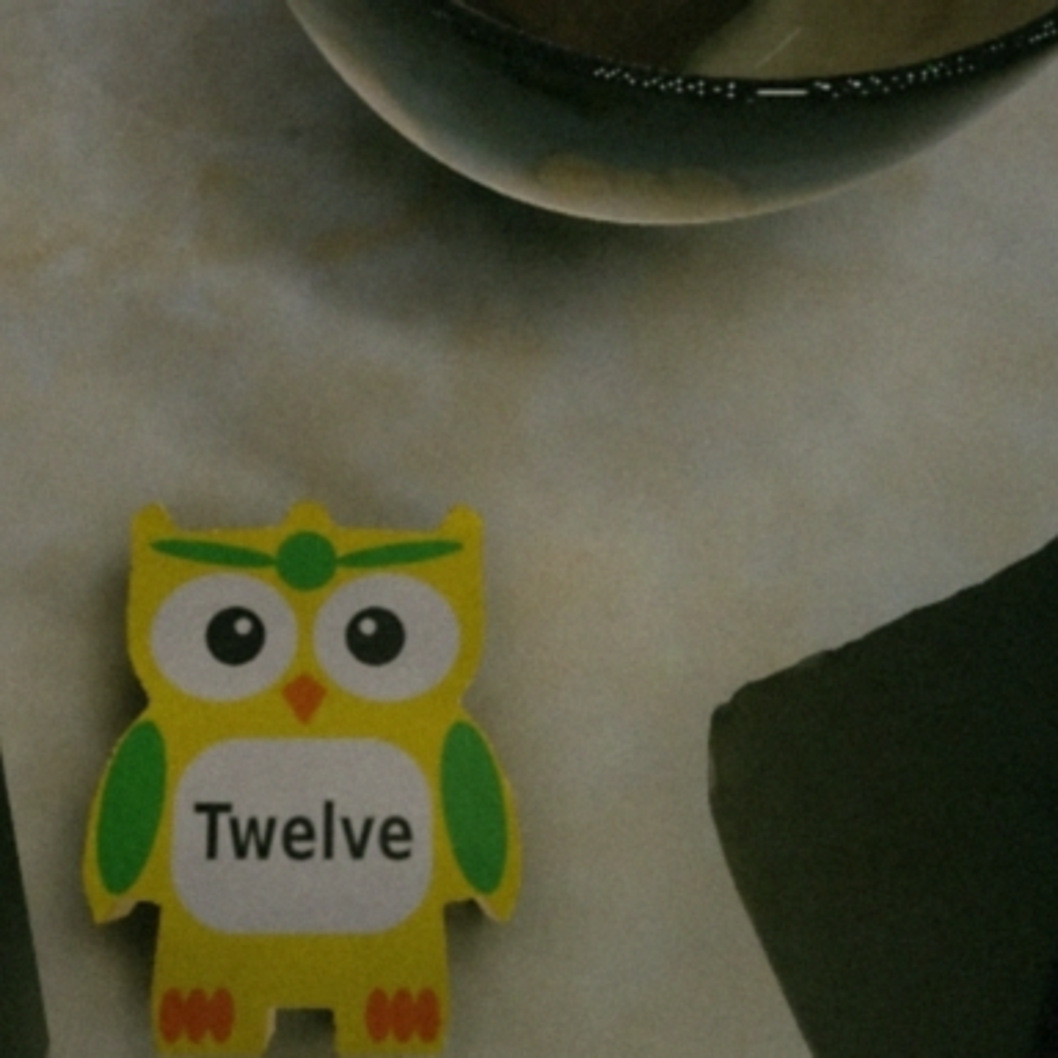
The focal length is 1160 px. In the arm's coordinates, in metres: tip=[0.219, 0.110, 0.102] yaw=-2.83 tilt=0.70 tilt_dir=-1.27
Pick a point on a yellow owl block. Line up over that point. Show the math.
Yellow owl block: at (340, 844)
Going straight down, the gripper lands at: (325, 720)
Gap right in the image ≈ 0.002 m
Gap up in the image ≈ -0.015 m
Image right, in the arm's axes = (cos(yaw), sin(yaw)) = (cos(-2.83), sin(-2.83)) = (-0.952, -0.307)
Image up, in the arm's axes = (-sin(yaw), cos(yaw)) = (0.307, -0.952)
Move = gap right · image right + gap up · image up = 0.002 · (-0.952, -0.307) + (-0.015) · (0.307, -0.952) = (-0.007, 0.014) m
Target = tip + move = (0.219, 0.110) + (-0.007, 0.014) = (0.212, 0.124) m
Distance to move = √((-0.007)² + 0.014²) = 0.016 m
Already lined up (within 0.02 m)? 0.016 < 0.02, so yes
